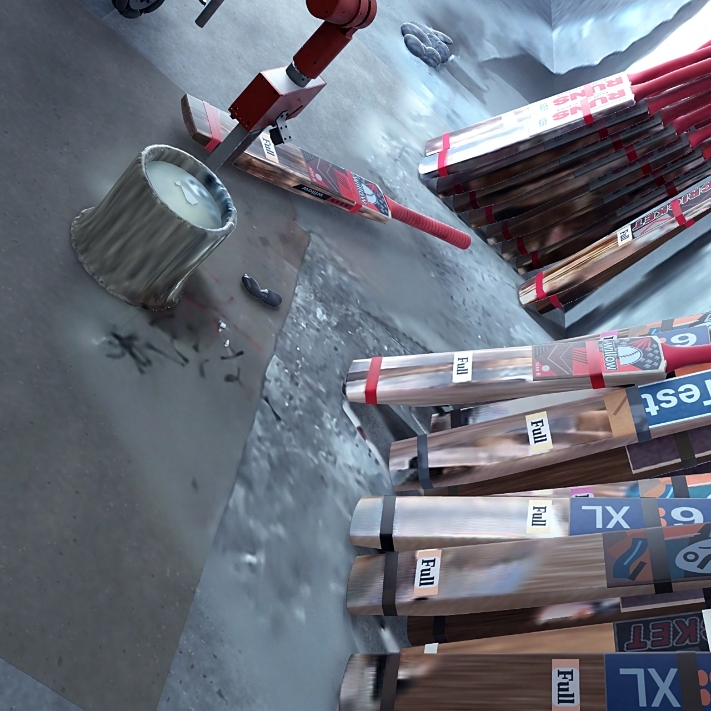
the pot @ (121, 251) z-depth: 1.4 meters.
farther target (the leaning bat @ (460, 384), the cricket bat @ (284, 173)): The cricket bat.
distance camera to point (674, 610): 1.3 meters.
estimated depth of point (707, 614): 1.3 meters.
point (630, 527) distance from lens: 1.4 meters.
